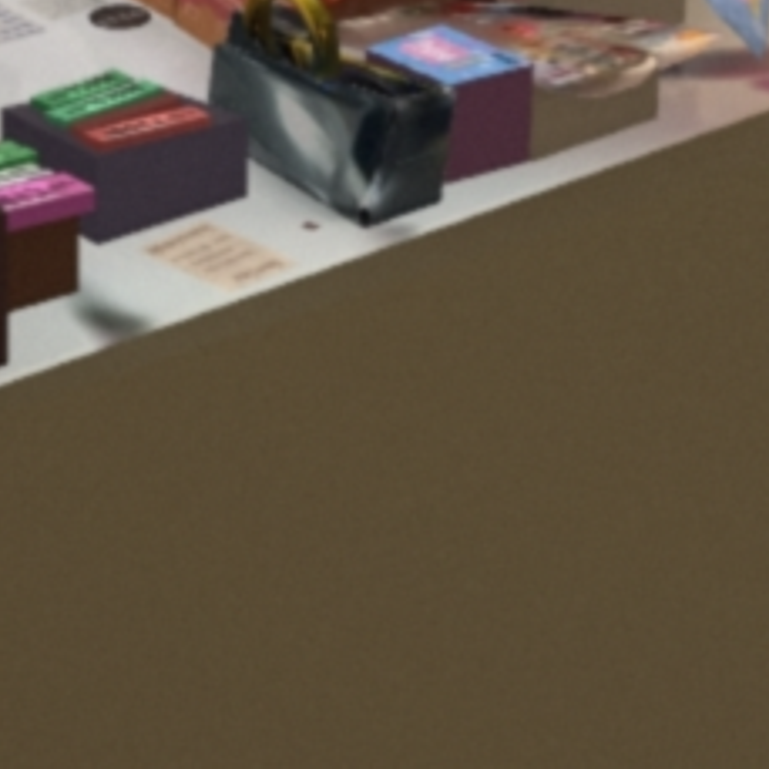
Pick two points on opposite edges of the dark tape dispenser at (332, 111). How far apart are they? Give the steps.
True size ≈ 10.7 cm
Opposite edges: (285, 177), (369, 61)
Apparent size = √((369 − 285)² + (177 − 61)²) = 143 px
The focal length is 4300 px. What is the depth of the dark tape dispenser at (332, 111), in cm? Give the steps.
Depth = focal length × true size ÷ apparent size = 4300 × 10.7 ÷ 143 = 321.7 cm
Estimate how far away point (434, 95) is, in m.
3.115
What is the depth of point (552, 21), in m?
3.333
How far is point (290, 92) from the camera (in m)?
3.162
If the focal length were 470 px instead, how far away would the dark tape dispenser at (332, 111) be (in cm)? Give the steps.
Depth = focal length × true size ÷ apparent size = 470 × 10.7 ÷ 143 = 35.2 cm
